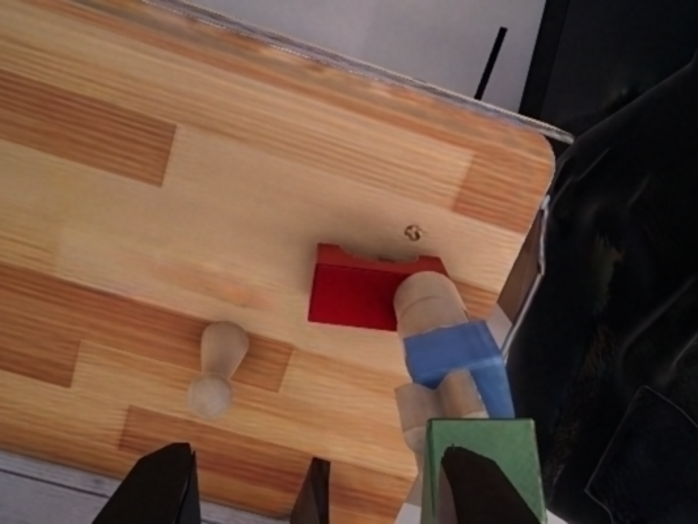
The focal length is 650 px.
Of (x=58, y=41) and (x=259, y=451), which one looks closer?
(x=58, y=41)

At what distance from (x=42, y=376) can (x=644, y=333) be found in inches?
13.90

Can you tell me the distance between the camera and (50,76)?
284 millimetres

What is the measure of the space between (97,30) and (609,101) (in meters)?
0.468

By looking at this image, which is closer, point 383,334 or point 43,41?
point 43,41

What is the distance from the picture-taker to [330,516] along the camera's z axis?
0.374 meters

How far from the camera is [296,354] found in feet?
1.108

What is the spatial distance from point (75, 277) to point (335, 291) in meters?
0.132

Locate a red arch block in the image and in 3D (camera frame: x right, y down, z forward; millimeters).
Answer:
[363, 284], at (6, 10, 292)

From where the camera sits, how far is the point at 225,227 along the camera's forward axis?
312 mm

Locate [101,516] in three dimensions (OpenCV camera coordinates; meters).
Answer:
(-0.044, 0.046, 0.115)

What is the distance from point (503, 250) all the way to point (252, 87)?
5.64 inches

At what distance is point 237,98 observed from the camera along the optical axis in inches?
11.49

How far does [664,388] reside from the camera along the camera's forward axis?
14.82 inches

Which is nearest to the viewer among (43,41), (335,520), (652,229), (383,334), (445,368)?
(445,368)

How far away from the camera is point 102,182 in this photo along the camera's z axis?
0.302m

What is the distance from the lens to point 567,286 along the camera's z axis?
55.7cm

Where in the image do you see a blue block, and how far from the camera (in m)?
[469,349], 0.217 m

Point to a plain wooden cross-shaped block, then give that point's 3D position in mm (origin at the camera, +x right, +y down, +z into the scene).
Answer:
(457, 398), at (32, 40, 194)

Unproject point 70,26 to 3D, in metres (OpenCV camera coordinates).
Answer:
(-0.121, -0.102, 0.278)
